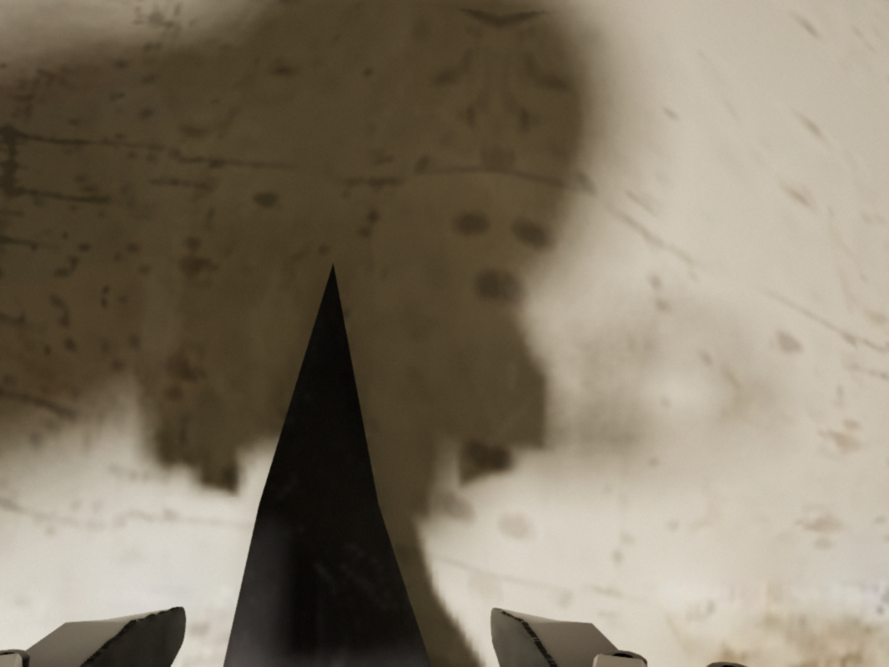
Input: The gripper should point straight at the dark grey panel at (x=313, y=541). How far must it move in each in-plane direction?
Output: Left: 7 millimetres / up: 15 millimetres
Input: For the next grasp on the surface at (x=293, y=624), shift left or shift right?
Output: Left
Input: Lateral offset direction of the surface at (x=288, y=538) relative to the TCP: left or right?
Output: Left
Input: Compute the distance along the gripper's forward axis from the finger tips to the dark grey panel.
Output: 11 millimetres
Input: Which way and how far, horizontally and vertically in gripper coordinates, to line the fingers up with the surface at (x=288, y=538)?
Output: Left: 13 millimetres / up: 16 millimetres
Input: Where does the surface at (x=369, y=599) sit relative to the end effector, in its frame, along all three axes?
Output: Right: 7 millimetres / up: 1 millimetre / forward: 12 millimetres
